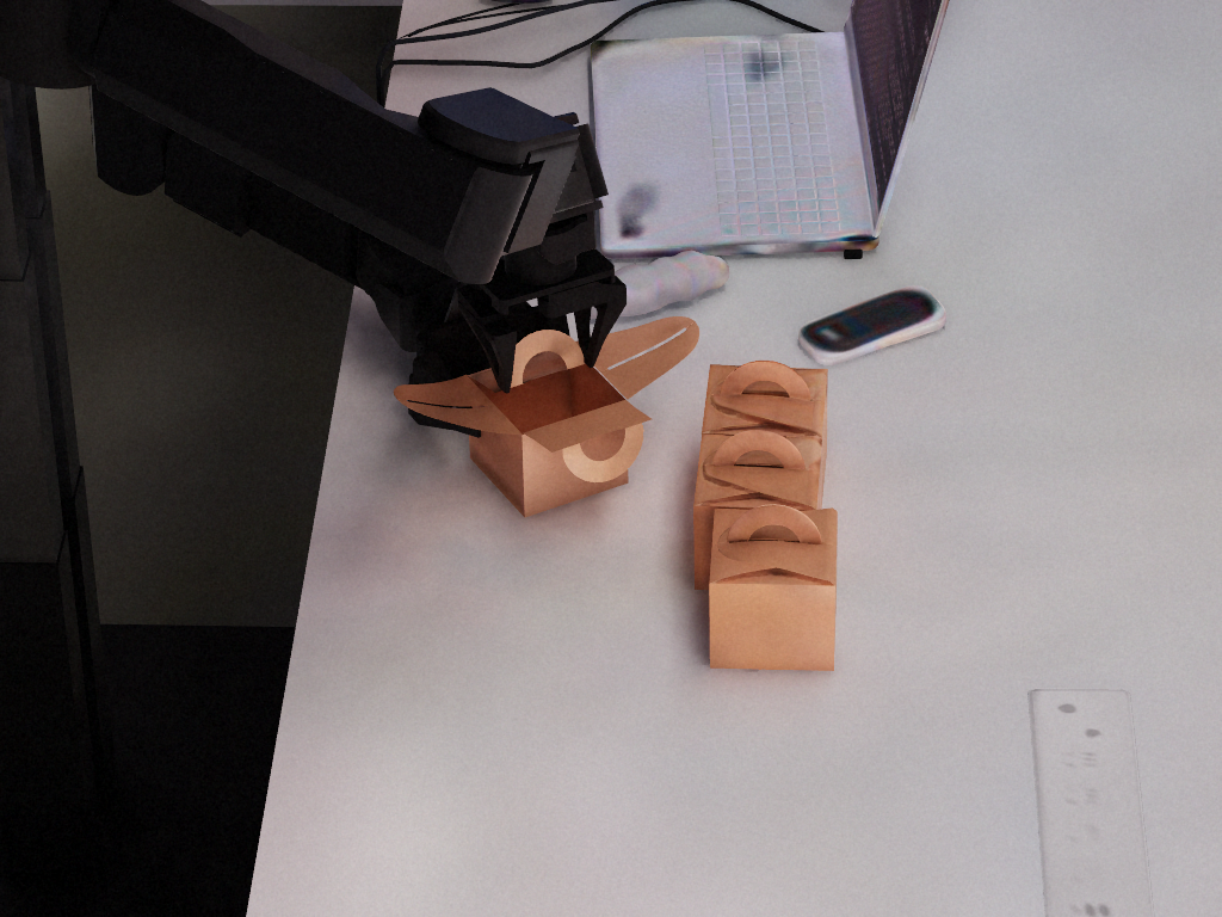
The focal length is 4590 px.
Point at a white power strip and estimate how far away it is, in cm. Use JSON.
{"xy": [1073, 730], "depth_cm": 345.0}
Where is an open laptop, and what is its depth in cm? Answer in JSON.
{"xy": [820, 142], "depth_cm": 411.8}
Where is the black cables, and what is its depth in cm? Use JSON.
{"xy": [575, 48], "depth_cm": 427.4}
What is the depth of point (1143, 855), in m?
3.33
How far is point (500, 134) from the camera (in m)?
3.26
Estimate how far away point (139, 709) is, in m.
4.29
